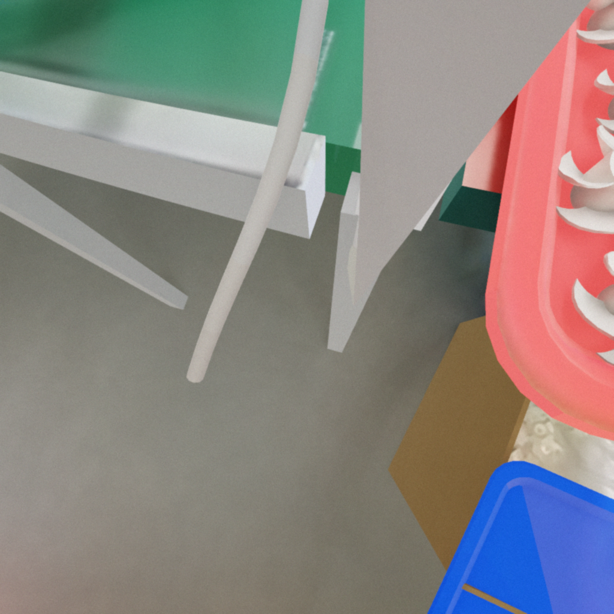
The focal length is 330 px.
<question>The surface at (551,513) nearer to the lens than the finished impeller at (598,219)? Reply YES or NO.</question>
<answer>NO</answer>
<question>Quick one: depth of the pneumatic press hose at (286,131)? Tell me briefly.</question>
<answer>Estimated at 0.109 metres.</answer>
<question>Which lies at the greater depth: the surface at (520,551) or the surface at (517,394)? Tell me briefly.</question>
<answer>Farther: the surface at (517,394)</answer>
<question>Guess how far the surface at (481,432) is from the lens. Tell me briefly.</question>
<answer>It's 0.480 metres away.</answer>
